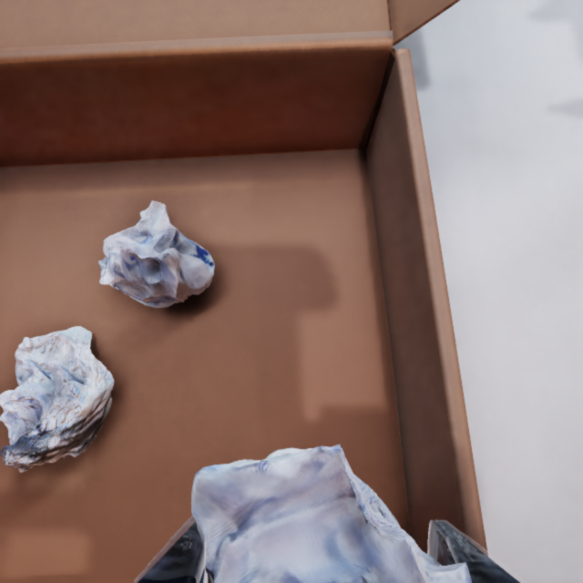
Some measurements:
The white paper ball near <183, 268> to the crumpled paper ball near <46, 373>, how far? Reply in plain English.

Estimated: 6.8 centimeters.

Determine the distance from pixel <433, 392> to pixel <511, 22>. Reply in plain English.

Looks like 21.0 centimeters.

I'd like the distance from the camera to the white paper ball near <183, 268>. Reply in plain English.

Close to 18.2 centimeters.

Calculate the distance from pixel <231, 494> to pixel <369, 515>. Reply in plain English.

I get 2.2 centimeters.

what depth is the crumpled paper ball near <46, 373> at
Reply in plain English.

Roughly 18.1 centimeters.

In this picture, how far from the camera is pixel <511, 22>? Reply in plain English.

Approximately 24.1 centimeters.

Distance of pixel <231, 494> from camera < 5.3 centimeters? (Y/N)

N

